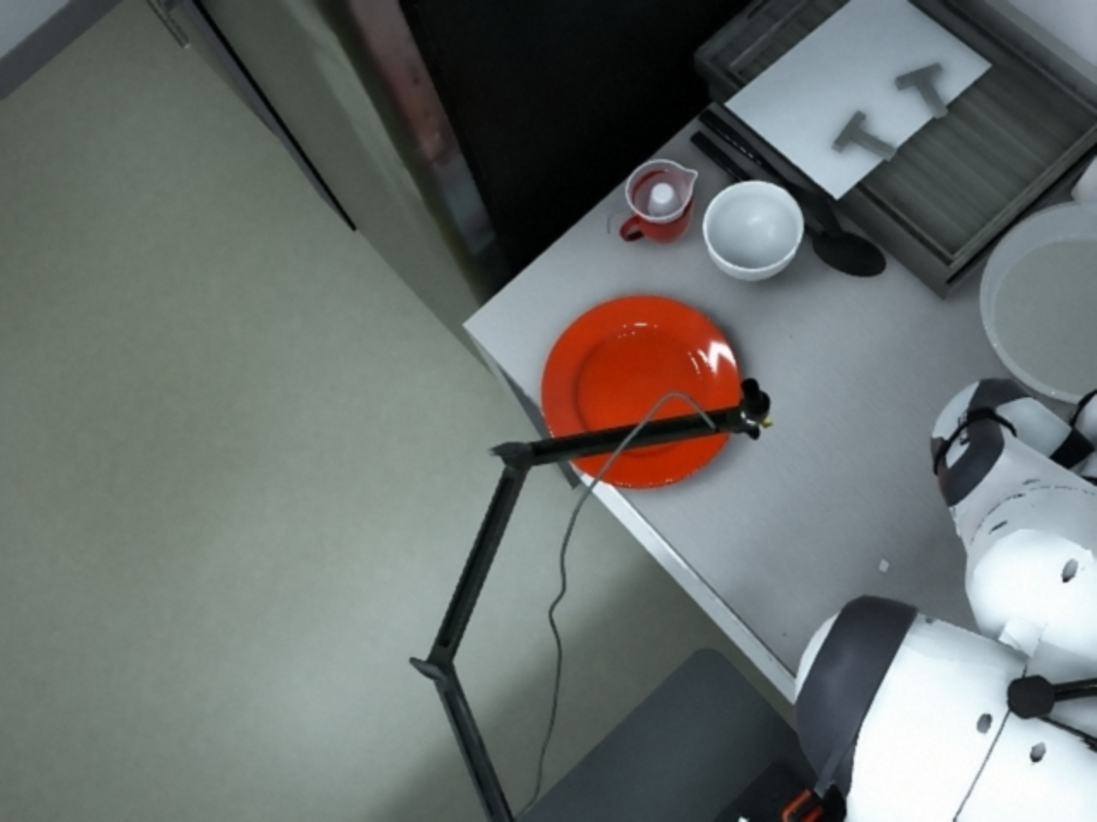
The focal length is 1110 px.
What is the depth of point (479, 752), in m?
1.080
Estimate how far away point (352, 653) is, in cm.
238.4
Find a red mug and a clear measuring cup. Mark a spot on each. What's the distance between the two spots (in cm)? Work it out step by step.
Red mug: pixel (665, 235), depth ≈ 149.4 cm
Clear measuring cup: pixel (681, 178), depth ≈ 147.8 cm
Gap across the image ≈ 7.5 cm
Depth gap = 149.4 − 147.8 = 1.6 cm
Straight-line distance = √(gap across the image² + depth gap²) = √(7.5² + 1.6²) = 7.7 cm
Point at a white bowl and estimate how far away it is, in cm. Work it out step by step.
Position in the image: (770, 235)
Edge pixels: (707, 207), (796, 251)
Size in pixels = √((796 − 707)² + (251 − 207)²) = 99 px
Actual size ≈ 13.0 cm
Depth = focal length × actual size / size in pixels = 1110 × 13.0 / 99 = 145.8 cm
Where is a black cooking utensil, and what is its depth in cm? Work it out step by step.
Position in the image: (815, 206)
Edge pixels: (705, 109), (843, 231)
Size in pixels = √((843 − 705)² + (231 − 109)²) = 184 px
Actual size ≈ 26.6 cm
Depth = focal length × actual size / size in pixels = 1110 × 26.6 / 184 = 160.5 cm
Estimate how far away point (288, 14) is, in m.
1.165
